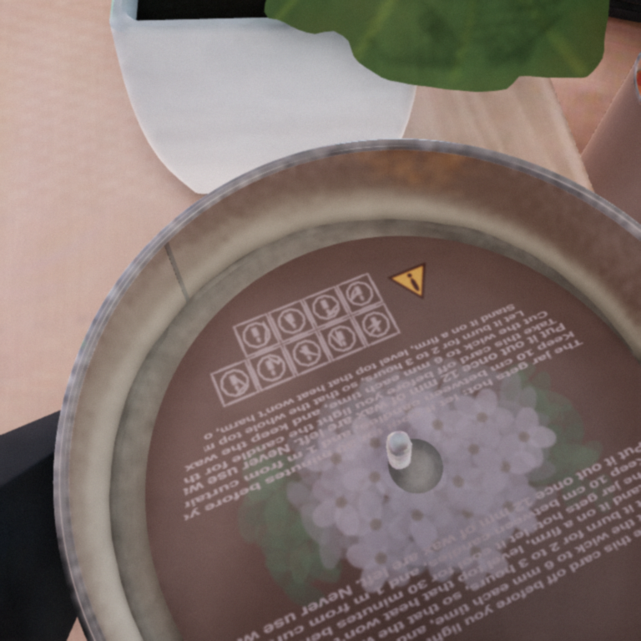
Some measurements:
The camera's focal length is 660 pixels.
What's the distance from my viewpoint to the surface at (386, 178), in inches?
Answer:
4 in
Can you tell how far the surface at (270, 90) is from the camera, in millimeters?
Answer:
142 mm
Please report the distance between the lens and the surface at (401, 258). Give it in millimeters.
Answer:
96 mm
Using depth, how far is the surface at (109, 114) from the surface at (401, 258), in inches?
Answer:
5 in
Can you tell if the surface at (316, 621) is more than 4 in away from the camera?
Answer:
no
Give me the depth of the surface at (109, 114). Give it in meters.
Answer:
0.20 m
